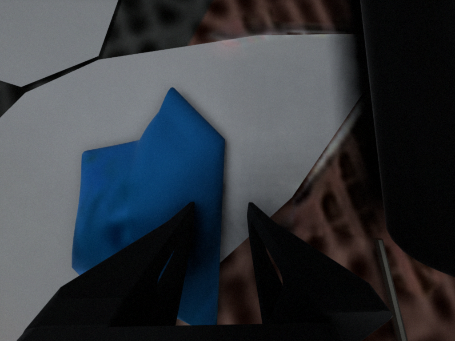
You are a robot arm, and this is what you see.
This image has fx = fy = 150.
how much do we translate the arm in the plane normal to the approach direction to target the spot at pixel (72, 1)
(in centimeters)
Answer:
15 cm left; 16 cm up
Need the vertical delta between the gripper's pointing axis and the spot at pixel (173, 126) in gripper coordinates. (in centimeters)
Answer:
6 cm up
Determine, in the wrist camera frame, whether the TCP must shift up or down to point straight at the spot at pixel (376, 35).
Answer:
up
